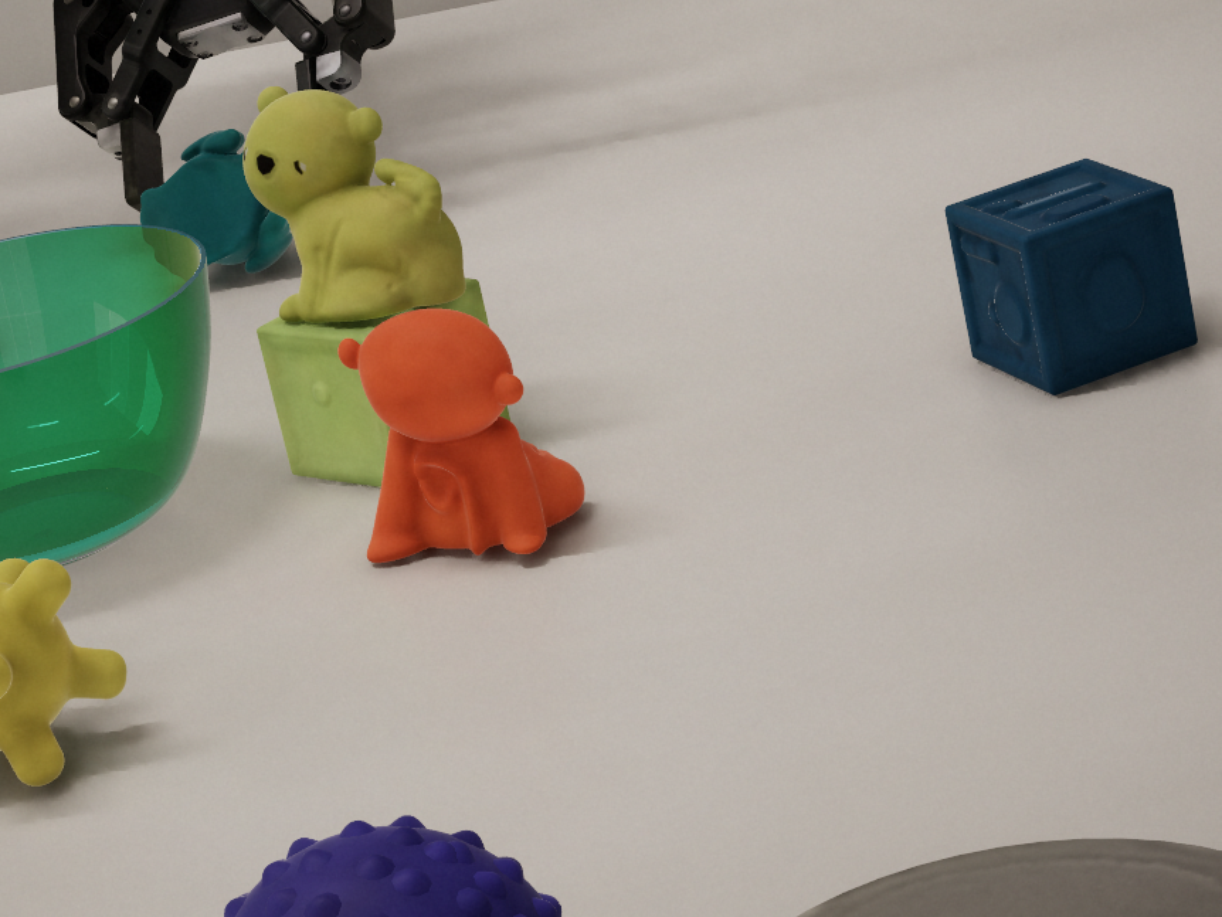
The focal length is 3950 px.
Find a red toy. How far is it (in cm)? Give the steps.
Pixel: (438, 445)
Opposite edges: (445, 309), (480, 554)
Size in pixels = sqrt((480 - 445)^2 + (554 - 309)^2) = 247 px
Physical size ≈ 7.7 cm
Depth = focal length * physical size / size in pixels = 3950 * 7.7 / 247 = 123.1 cm
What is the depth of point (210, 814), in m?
1.084
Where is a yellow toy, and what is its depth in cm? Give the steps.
Pixel: (407, 238)
Opposite edges: (323, 91), (379, 317)
Size in pixels = sqrt((379 - 323)^2 + (317 - 91)^2) = 233 px
Physical size ≈ 7.9 cm
Depth = focal length * physical size / size in pixels = 3950 * 7.9 / 233 = 133.9 cm
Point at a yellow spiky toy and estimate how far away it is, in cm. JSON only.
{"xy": [17, 672], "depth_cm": 111.4}
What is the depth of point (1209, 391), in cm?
121.6
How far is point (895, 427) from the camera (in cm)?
124.6
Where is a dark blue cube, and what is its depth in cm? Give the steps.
Pixel: (1105, 277)
Opposite edges: (961, 297), (1183, 255)
Size in pixels = sqrt((1183 - 961)^2 + (297 - 255)^2) = 226 px
Physical size ≈ 7.5 cm
Depth = focal length * physical size / size in pixels = 3950 * 7.5 / 226 = 131.1 cm
